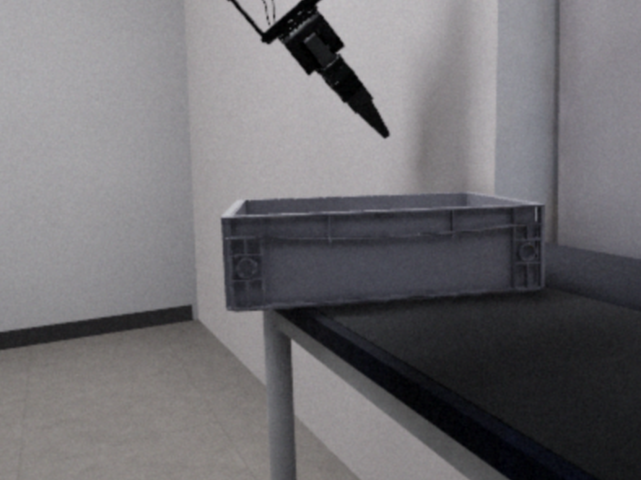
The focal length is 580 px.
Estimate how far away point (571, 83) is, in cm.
110.8
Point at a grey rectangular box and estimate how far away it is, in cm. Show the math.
Location: (438, 238)
Edges: (223, 256), (544, 238)
Size in the image = sqrt((544 - 223)^2 + (256 - 238)^2) = 322 px
True size ≈ 38.9 cm
Depth = focal length * true size / size in the image = 580 * 38.9 / 322 = 70.1 cm
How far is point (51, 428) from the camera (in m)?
2.054
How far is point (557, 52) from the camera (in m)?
1.169
